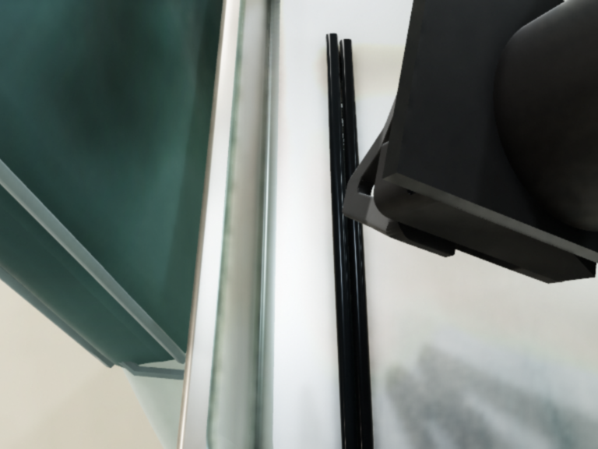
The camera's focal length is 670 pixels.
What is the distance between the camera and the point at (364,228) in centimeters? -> 32.9 cm
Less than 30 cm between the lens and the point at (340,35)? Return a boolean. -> False
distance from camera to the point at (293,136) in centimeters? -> 37.1 cm
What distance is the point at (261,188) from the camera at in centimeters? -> 34.5 cm
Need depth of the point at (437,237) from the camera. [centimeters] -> 18.5 cm
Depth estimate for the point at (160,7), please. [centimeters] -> 31.3 cm
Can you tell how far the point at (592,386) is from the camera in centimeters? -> 27.4 cm
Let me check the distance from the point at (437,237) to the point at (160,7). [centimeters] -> 19.5 cm
